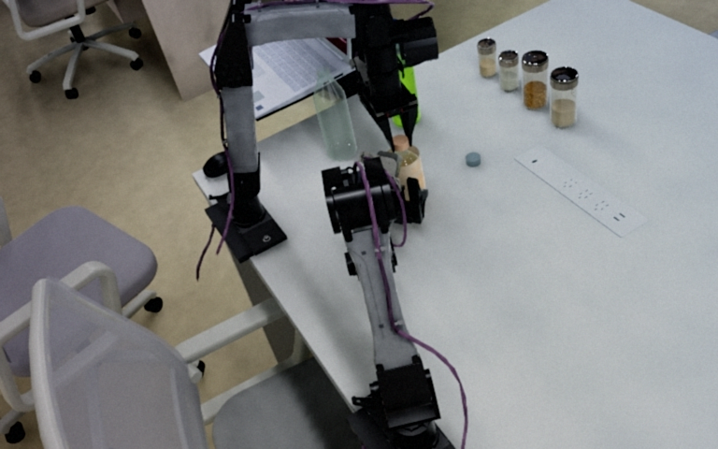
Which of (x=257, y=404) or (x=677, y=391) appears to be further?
(x=257, y=404)

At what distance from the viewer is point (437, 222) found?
1.417 meters

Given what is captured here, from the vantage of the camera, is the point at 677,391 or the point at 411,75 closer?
the point at 677,391

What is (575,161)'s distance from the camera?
4.832 ft

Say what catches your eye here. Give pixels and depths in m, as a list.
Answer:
- glass seasoning jar [564, 114]: 1.521 m
- water bottle [334, 122]: 1.526 m
- flat white strip [551, 166]: 1.473 m

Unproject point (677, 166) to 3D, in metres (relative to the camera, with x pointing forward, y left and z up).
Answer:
(1.411, -0.620, 0.112)

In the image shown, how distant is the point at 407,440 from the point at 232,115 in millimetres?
643

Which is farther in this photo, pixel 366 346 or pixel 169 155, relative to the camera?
pixel 169 155

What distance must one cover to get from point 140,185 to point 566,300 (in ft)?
6.932

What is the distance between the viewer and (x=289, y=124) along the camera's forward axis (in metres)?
3.046

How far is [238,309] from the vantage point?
235.7cm

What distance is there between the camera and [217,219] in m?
1.518

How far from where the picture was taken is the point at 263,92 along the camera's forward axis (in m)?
1.645

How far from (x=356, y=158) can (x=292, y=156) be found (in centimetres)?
15.4

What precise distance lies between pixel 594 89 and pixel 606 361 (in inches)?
28.83

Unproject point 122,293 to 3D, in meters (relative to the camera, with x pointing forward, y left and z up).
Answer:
(1.849, 0.602, -0.175)

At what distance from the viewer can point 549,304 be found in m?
1.231

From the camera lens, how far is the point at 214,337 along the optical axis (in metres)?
1.472
